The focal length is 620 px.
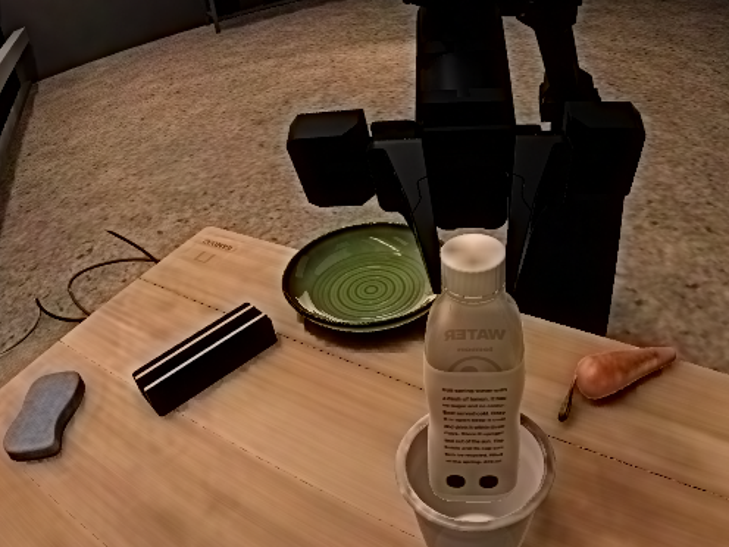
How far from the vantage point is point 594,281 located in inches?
39.23

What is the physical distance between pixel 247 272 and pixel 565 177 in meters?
0.564

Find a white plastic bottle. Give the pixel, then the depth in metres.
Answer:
(473, 355), 0.298 metres

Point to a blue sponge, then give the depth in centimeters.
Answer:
(28, 430), 59.3 centimeters

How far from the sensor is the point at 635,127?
285mm

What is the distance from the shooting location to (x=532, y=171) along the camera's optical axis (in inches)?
11.42

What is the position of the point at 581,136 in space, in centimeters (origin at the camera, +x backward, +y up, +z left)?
(-31.9, 7.5, -11.8)

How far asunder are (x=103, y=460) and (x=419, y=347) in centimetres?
35.1

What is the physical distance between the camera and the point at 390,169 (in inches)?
12.57

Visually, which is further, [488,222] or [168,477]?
[168,477]

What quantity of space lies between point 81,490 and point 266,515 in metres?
0.199

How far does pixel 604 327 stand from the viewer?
111.6 centimetres

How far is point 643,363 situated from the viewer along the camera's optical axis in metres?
0.556

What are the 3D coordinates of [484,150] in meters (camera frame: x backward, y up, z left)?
(-0.325, 0.066, -0.064)

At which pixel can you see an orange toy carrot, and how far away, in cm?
[591,378], 54.0 cm

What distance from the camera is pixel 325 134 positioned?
314 millimetres

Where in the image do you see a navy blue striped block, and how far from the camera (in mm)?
[224,344], 646 mm

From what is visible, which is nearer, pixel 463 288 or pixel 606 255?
pixel 463 288

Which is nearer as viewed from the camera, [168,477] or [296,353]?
[168,477]

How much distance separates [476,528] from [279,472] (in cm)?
24.9

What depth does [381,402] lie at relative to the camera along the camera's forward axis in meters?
0.598
